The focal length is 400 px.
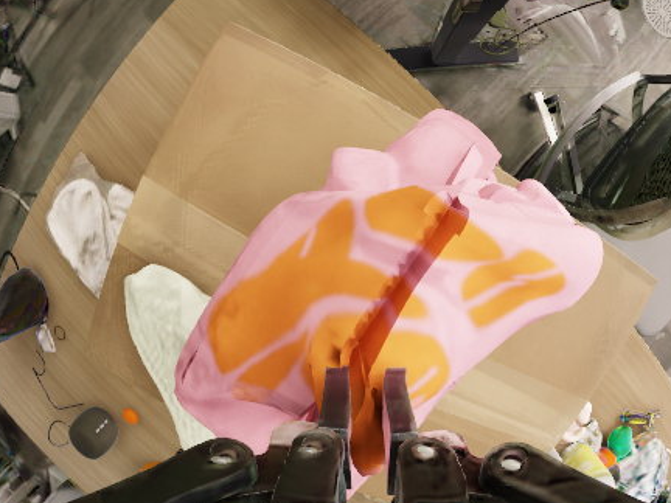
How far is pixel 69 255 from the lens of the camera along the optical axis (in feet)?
1.96

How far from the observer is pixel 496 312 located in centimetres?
12.8

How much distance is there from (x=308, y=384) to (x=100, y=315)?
0.31m

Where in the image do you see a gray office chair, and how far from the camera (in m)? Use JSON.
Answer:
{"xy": [665, 205], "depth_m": 0.364}

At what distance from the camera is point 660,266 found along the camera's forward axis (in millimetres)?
680

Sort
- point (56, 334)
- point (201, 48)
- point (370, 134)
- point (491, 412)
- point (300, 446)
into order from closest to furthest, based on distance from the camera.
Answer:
point (300, 446) → point (370, 134) → point (491, 412) → point (201, 48) → point (56, 334)

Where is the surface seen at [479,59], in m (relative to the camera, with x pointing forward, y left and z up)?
(1.099, -0.448, 0.607)

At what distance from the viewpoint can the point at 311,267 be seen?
0.15 meters

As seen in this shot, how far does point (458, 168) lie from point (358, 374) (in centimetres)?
11.8

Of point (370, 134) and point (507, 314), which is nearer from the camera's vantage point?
point (507, 314)

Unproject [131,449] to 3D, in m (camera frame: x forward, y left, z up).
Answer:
(0.696, 0.435, -0.418)

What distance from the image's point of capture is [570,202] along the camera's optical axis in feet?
3.62

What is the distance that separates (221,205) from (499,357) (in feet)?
0.87

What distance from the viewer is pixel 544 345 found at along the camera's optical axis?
0.31 metres

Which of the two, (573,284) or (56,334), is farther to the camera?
(56,334)

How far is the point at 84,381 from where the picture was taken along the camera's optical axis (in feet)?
2.20

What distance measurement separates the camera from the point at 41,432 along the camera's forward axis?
72.7 cm

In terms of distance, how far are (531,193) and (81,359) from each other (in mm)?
808
